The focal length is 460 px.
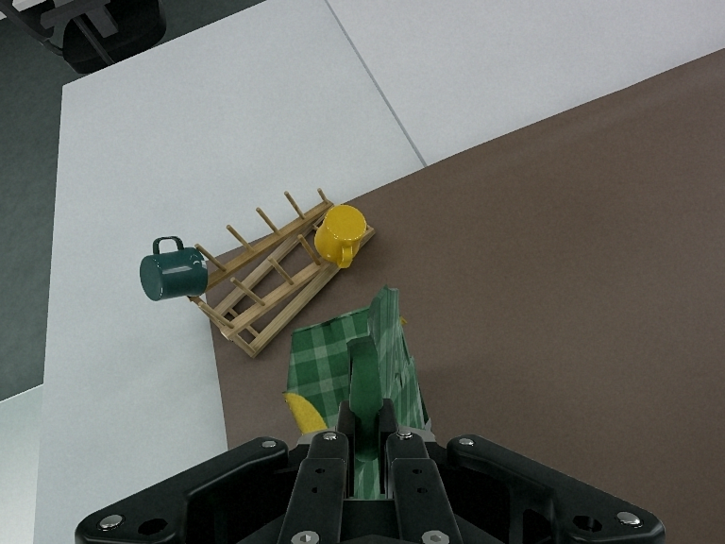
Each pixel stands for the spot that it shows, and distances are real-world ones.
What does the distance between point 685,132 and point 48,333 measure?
1.197 meters

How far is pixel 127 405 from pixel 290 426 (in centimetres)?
28.8

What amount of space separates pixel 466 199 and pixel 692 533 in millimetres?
547

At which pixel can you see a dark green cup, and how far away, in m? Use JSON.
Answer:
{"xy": [191, 271], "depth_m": 0.672}

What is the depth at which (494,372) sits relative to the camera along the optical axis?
0.654 metres

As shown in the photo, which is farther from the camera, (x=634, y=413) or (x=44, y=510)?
(x=44, y=510)

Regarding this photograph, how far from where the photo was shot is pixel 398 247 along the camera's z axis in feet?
2.609

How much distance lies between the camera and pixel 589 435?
58.8cm

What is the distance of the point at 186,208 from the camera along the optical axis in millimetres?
961

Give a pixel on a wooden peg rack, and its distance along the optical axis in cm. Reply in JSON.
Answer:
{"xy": [242, 321], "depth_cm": 68.6}

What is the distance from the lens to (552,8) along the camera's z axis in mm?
1017

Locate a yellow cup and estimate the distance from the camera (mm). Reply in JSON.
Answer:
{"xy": [334, 240], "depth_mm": 710}

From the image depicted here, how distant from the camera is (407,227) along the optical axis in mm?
814

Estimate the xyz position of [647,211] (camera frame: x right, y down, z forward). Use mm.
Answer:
(449, -96, 729)

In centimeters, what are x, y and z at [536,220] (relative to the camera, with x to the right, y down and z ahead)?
(28.8, -8.5, 76.4)

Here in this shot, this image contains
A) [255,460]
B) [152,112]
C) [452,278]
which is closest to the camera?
[255,460]

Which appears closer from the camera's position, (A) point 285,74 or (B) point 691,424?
(B) point 691,424

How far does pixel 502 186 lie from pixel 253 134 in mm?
560

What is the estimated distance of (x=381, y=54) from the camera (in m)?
1.067

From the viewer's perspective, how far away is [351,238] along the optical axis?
710 mm
